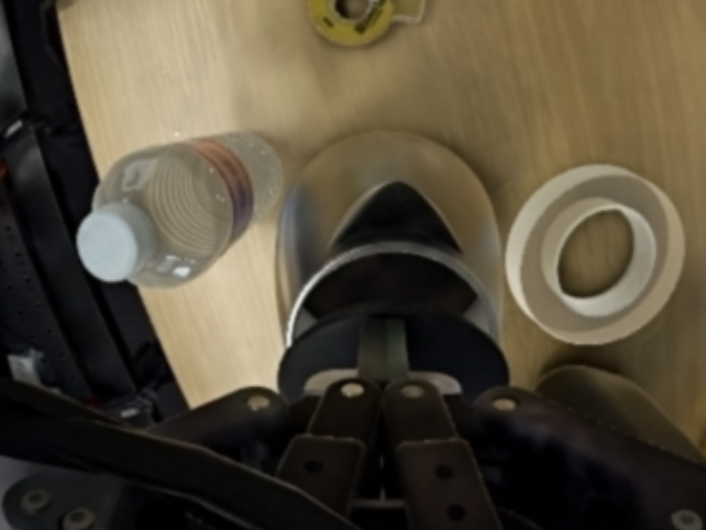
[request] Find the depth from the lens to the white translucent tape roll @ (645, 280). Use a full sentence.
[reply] From where the picture was taken, the white translucent tape roll @ (645, 280) is about 33.4 centimetres away.
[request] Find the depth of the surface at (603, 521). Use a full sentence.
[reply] From where the picture was taken, the surface at (603, 521) is about 8.6 centimetres away.
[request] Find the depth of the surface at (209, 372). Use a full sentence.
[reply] From where the picture was taken, the surface at (209, 372) is about 40.4 centimetres away.
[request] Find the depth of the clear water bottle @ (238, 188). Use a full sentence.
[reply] From where the picture was taken, the clear water bottle @ (238, 188) is about 24.0 centimetres away.
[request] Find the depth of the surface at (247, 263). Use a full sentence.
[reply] From where the picture was taken, the surface at (247, 263) is about 37.5 centimetres away.
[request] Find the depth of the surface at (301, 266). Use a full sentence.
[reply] From where the picture was taken, the surface at (301, 266) is about 19.8 centimetres away.
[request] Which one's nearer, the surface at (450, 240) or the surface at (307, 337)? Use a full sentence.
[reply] Looking at the surface at (450, 240) and the surface at (307, 337), what sits nearer the lens is the surface at (307, 337).
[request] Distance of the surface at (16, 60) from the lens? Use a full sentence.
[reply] The surface at (16, 60) lies at roughly 37.9 centimetres from the camera.
